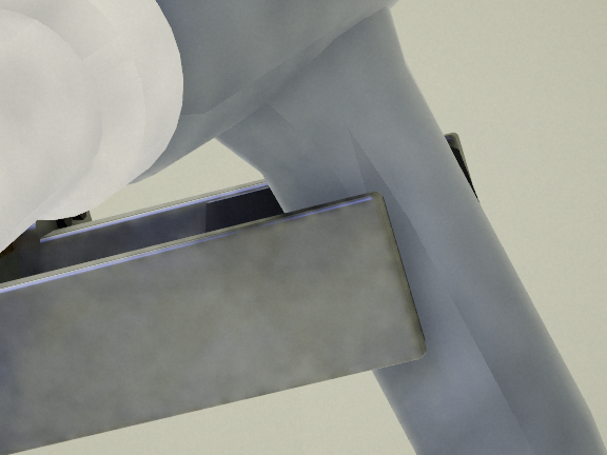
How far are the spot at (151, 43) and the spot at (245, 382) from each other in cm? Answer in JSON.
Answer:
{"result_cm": 8.5}
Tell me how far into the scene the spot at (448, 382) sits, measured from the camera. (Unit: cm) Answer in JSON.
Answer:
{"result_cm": 47.3}
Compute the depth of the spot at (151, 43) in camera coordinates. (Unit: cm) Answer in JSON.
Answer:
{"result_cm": 40.9}
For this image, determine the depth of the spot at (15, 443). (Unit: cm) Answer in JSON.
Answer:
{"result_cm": 48.6}
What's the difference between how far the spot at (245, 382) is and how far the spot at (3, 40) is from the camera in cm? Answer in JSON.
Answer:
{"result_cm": 7.9}
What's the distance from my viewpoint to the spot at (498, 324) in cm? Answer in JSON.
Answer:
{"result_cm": 47.7}
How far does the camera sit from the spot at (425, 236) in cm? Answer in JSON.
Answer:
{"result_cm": 47.4}
